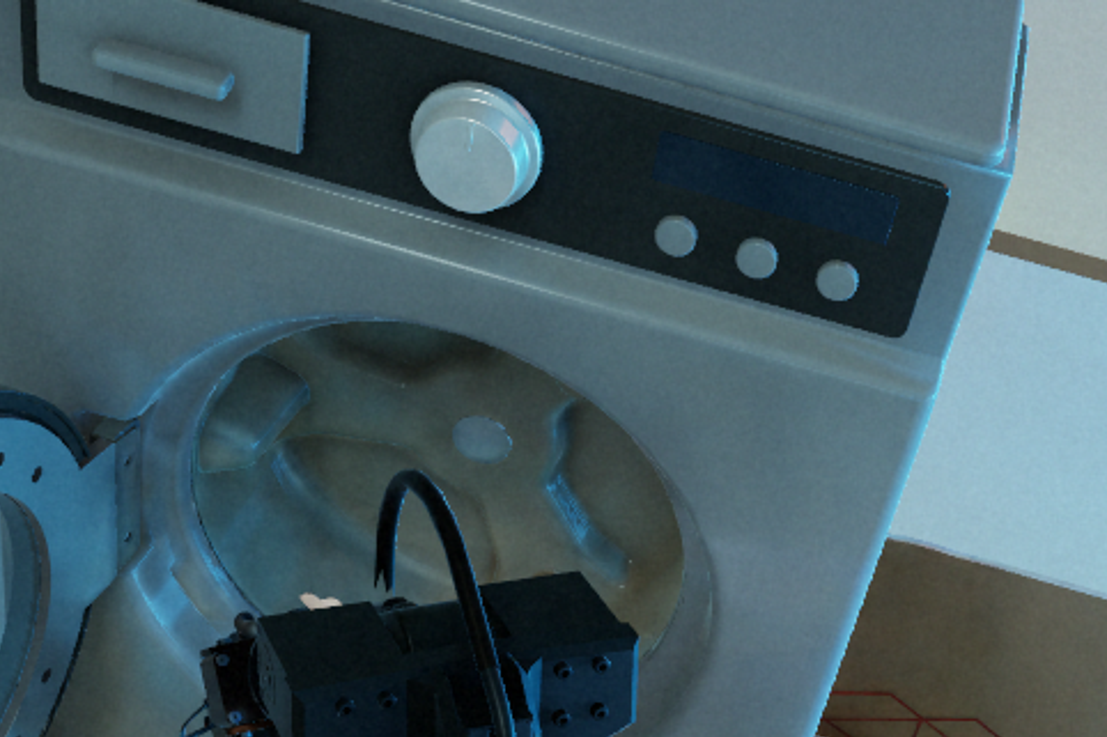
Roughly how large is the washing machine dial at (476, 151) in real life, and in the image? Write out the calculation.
Physical span ≈ 4.7 cm
Opposite edges: (476, 82), (476, 213)
Span in pixels = 213 - 82 = 131 px
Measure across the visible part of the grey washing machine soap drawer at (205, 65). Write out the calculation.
Physical span ≈ 10.2 cm
Opposite edges: (37, 19), (305, 93)
Span in pixels = √((305 - 37)² + (93 - 19)²) = 278 px
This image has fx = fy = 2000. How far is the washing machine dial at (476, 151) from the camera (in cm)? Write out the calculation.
Distance from the camera = focal length · physical span / span in pixels = 2000 · 4.7 / 131 = 71.8 cm
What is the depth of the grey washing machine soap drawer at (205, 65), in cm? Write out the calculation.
Distance from the camera = focal length · physical span / span in pixels = 2000 · 10.2 / 278 = 73.4 cm
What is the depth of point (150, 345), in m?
0.82
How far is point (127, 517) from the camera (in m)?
0.89
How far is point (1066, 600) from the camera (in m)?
1.09
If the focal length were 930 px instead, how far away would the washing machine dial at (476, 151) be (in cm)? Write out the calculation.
Distance from the camera = focal length · physical span / span in pixels = 930 · 4.7 / 131 = 33.4 cm
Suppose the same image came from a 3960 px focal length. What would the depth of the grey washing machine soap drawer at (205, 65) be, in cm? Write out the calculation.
Distance from the camera = focal length · physical span / span in pixels = 3960 · 10.2 / 278 = 145.3 cm
